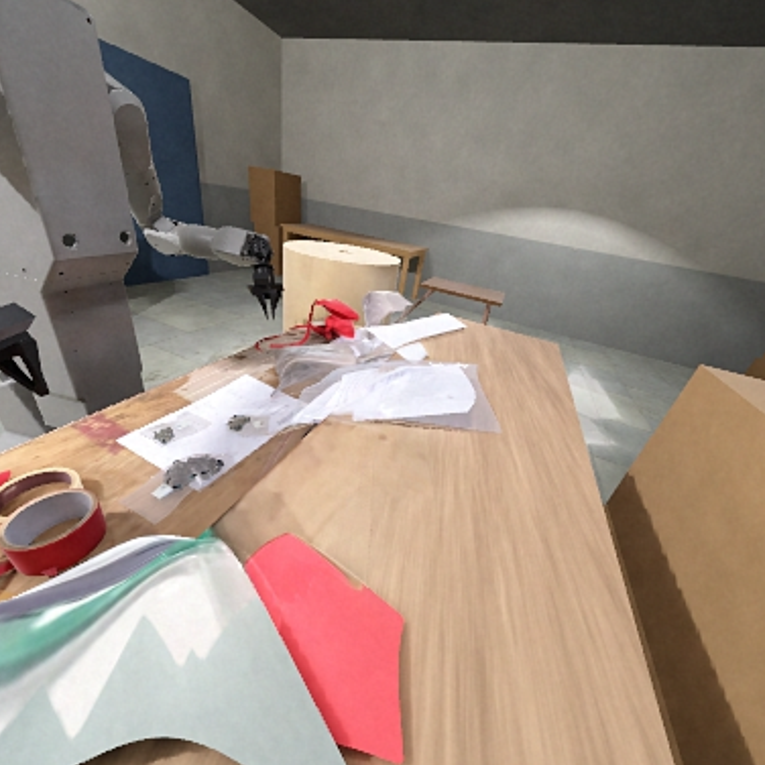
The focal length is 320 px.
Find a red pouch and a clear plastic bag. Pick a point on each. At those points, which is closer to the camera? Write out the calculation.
Red pouch: at (340, 678), depth ~ 21.8 cm
Clear plastic bag: at (418, 387), depth ~ 57.3 cm
Compare the depths: 21.8 < 57.3
Closer: red pouch
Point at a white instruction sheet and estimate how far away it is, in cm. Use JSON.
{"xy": [239, 391], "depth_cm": 76.3}
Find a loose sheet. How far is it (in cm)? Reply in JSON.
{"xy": [430, 328], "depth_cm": 91.6}
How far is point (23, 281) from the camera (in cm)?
63.9
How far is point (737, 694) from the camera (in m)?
0.334
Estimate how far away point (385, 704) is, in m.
0.211
